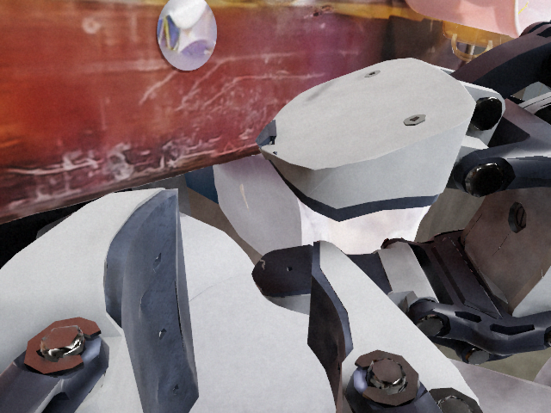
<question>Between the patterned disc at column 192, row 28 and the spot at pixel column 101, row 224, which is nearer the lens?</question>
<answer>spot at pixel column 101, row 224</answer>
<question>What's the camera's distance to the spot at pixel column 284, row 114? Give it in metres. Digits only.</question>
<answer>0.12</answer>
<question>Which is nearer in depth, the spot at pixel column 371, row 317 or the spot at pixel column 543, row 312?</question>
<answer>spot at pixel column 371, row 317</answer>
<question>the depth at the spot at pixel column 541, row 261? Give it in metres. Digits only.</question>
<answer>0.11</answer>
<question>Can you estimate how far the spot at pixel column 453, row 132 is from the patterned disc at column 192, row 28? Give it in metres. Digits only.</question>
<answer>0.28</answer>
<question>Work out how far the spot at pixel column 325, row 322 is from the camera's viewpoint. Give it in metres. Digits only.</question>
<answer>0.09</answer>
